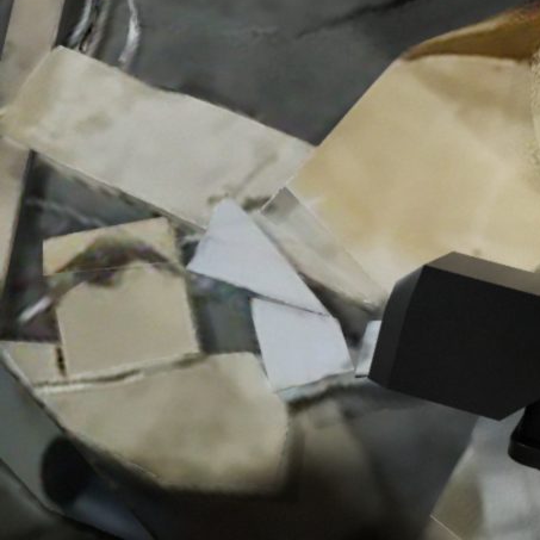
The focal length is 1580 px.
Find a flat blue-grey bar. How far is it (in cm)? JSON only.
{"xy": [38, 435], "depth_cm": 44.0}
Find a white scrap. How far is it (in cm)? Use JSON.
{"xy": [241, 246], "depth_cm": 46.3}
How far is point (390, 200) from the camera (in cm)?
47.3
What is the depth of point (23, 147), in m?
0.486
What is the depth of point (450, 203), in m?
0.472
